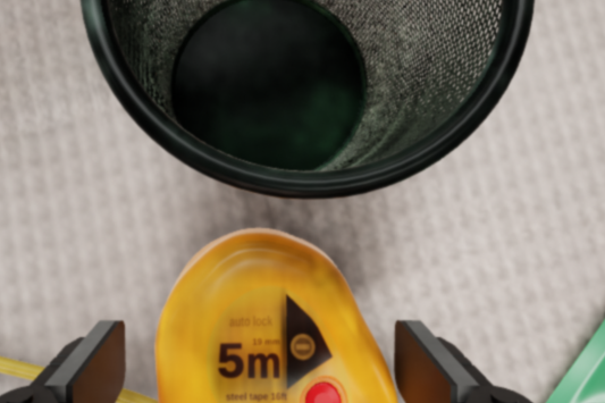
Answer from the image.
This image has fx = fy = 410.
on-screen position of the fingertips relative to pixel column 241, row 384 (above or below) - above
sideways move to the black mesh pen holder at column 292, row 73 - 1.4 cm to the right
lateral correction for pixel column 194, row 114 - 2.6 cm to the left
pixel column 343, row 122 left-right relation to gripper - right
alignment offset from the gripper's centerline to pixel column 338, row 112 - 3.2 cm to the right and 7.7 cm up
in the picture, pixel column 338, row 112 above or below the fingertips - above
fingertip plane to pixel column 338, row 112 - 3.2 cm
